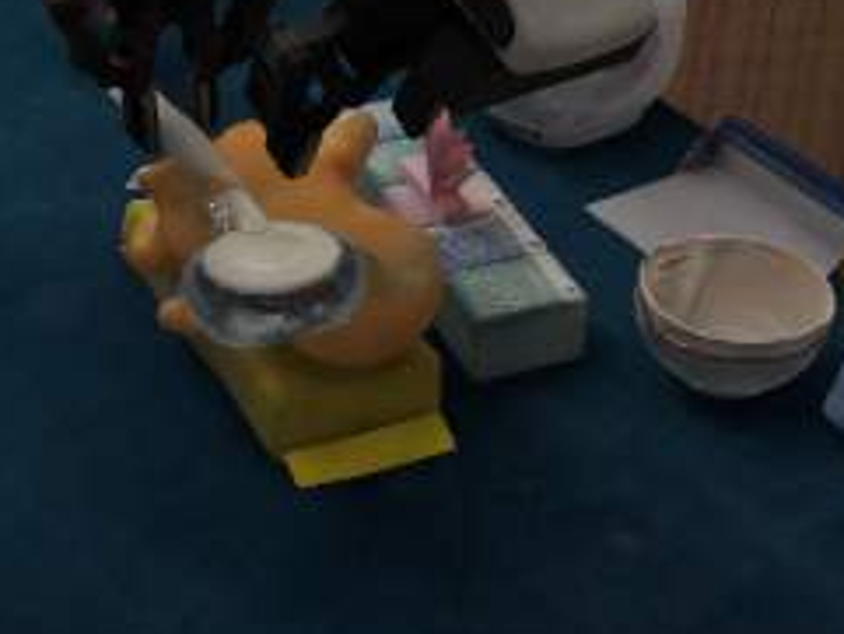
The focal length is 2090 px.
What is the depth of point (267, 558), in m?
1.12
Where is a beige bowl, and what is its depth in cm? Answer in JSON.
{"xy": [786, 309], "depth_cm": 129.1}
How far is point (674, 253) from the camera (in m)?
1.30
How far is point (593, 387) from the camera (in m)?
1.27
